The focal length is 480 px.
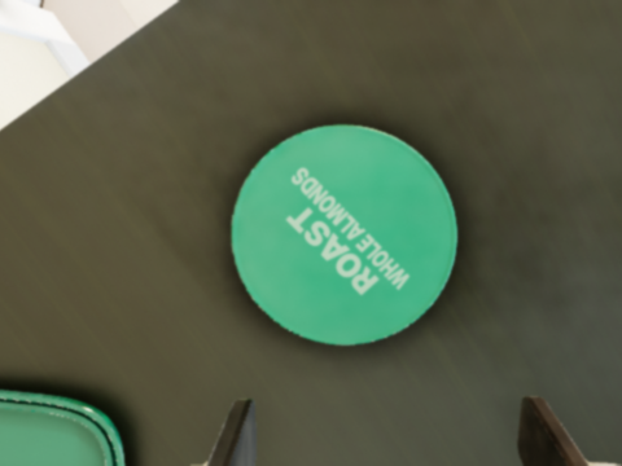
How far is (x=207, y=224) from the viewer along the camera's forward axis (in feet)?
0.649

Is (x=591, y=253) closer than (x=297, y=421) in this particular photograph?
Yes

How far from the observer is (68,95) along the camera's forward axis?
7.58 inches

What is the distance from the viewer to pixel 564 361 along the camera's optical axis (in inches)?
7.66

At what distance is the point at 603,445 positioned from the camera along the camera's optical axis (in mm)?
201

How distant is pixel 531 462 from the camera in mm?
138

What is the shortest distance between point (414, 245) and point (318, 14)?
0.093 m

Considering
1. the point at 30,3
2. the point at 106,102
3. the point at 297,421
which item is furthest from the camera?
the point at 30,3

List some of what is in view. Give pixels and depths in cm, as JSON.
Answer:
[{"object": "green round lid", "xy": [323, 247], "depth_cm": 18.8}]

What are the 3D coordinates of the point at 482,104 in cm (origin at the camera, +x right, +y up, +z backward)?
(6.5, 4.9, -17.6)

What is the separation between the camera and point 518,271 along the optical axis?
0.188 metres

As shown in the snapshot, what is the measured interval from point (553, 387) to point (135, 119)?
0.205 metres

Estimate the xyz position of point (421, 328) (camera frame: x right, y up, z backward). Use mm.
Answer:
(47, -40, -198)

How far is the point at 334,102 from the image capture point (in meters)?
0.182

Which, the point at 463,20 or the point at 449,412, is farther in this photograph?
the point at 449,412

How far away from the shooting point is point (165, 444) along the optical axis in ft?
0.731

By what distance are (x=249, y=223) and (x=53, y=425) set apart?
131 mm

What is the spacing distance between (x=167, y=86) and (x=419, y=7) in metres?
0.099
